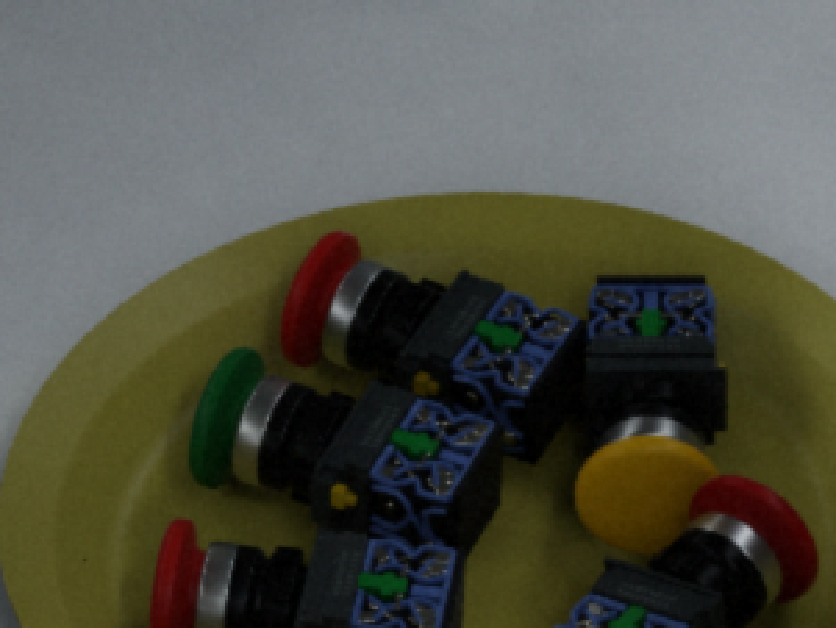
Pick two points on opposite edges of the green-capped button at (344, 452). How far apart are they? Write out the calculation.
Real span ~ 8.5 cm
Opposite edges: (197, 403), (499, 504)
Apparent span = sqrt((499 - 197)**2 + (504 - 403)**2) = 318 px
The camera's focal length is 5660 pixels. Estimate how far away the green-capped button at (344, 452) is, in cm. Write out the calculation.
Depth = focal length * real span / apparent span = 5660 * 8.5 / 318 = 151.3 cm
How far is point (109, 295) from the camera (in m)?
1.59
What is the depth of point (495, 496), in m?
1.51
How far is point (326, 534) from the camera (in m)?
1.47
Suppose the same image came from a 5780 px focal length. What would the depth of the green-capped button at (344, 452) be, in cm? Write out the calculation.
Depth = focal length * real span / apparent span = 5780 * 8.5 / 318 = 154.5 cm
